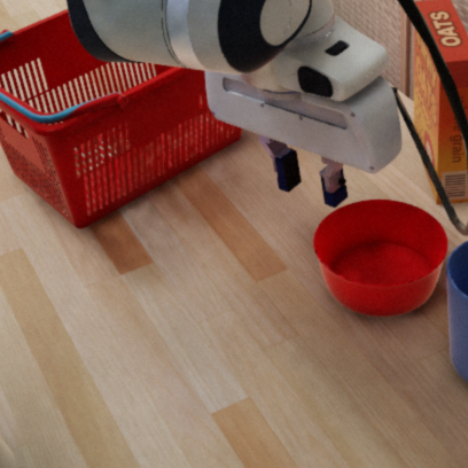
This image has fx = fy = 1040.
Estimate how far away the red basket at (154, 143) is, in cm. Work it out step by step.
Physical size: about 22.8 cm
Opposite edges: (50, 16), (150, 190)
Apparent size = sqrt((150 - 50)^2 + (190 - 16)^2) = 201 px
Distance from the camera = focal length * physical size / apparent size = 1040 * 22.8 / 201 = 118.0 cm
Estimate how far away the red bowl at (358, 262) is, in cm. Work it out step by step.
Physical size: about 11.5 cm
Opposite edges: (317, 258), (443, 258)
Apparent size = 443 - 317 = 126 px
Distance from the camera = focal length * physical size / apparent size = 1040 * 11.5 / 126 = 94.9 cm
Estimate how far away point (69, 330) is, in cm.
94.9
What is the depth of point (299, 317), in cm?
94.0
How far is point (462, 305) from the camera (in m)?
0.810
